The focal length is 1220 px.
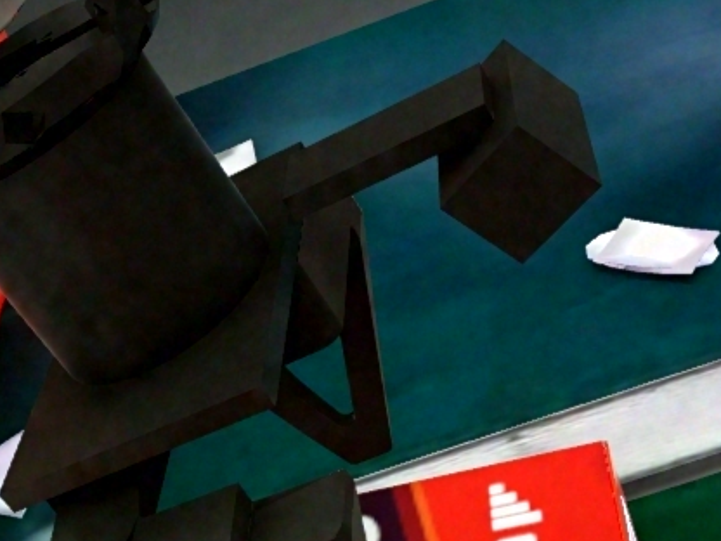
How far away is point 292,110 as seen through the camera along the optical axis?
754 millimetres

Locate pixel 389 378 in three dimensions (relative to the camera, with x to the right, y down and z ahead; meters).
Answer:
(0.012, 0.044, 0.503)

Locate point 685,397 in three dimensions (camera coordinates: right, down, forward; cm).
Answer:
(11.5, 4.5, 43.8)

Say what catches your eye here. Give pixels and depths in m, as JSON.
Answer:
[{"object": "white paper scrap", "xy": [661, 241], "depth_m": 0.512}]

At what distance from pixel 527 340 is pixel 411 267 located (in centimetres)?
8.8

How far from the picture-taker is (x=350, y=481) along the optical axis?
0.25 meters

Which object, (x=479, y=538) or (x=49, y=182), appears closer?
(x=49, y=182)

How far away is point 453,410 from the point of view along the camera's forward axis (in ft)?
1.56

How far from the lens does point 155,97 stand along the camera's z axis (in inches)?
10.06

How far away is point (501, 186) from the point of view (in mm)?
245

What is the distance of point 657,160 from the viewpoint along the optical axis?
0.57 m

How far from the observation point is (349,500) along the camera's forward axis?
0.25 m

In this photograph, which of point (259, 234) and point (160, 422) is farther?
point (259, 234)

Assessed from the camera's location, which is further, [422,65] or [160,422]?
[422,65]

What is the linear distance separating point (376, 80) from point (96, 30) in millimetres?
513

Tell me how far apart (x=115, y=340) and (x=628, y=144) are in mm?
384

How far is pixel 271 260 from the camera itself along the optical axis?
275 mm

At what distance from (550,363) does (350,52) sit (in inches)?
14.71
